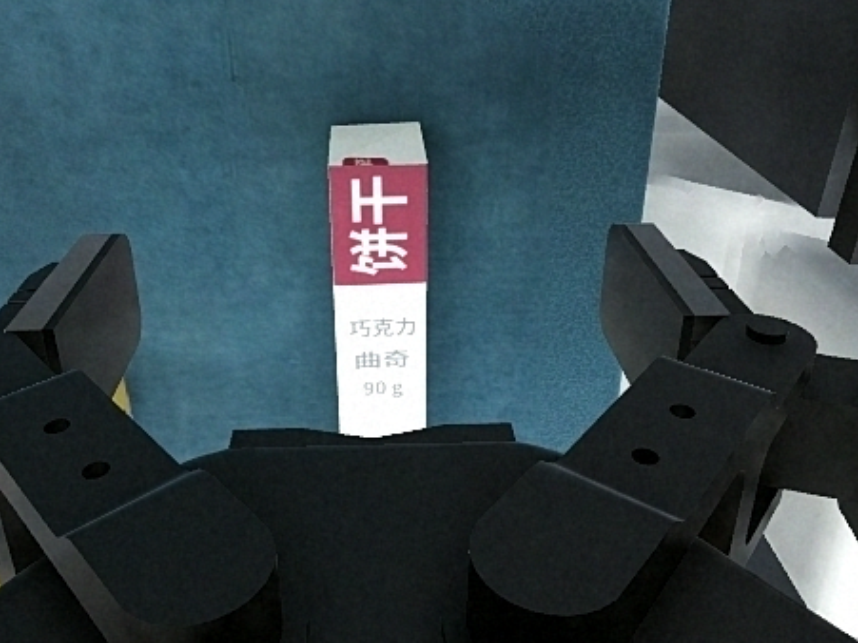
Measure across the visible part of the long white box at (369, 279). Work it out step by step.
Physical size ≈ 4.1 cm
Endpoints: (332, 279), (426, 279)
Size in the image = 426 - 332 = 94 px
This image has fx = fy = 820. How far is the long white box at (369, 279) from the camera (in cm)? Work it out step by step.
Distance from the camera = focal length × physical size / size in the image = 820 × 4.1 / 94 = 35.8 cm
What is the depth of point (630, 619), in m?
0.061
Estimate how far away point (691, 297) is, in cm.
11.6
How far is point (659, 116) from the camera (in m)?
0.719
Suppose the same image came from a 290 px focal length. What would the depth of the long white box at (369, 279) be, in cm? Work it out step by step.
Distance from the camera = focal length × physical size / size in the image = 290 × 4.1 / 94 = 12.6 cm
